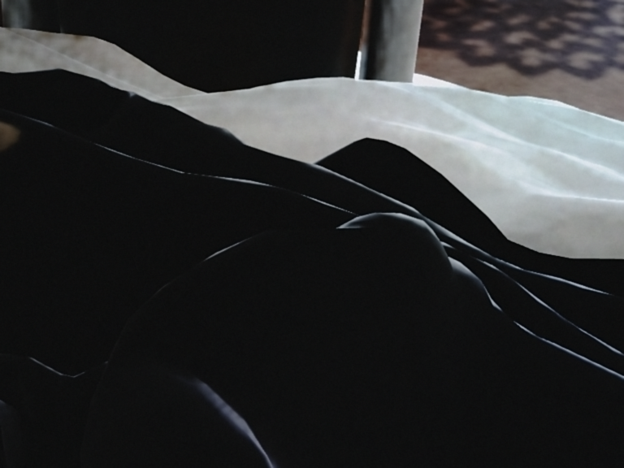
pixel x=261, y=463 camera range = 46.8 cm
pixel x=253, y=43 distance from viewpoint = 109.9 cm
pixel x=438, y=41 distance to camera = 224.5 cm
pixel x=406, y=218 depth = 54.2 cm
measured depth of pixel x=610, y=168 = 77.7 cm
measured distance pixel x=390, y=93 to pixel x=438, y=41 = 144.0 cm
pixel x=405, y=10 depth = 114.0 cm
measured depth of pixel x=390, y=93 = 81.4 cm
